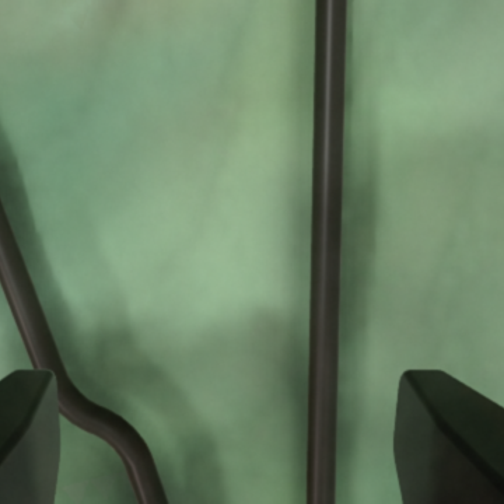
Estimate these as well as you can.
[request] The distance from the gripper fingertips to the spot at (107,447) is what? Write numbers in words.
[reply] one hundred seven millimetres
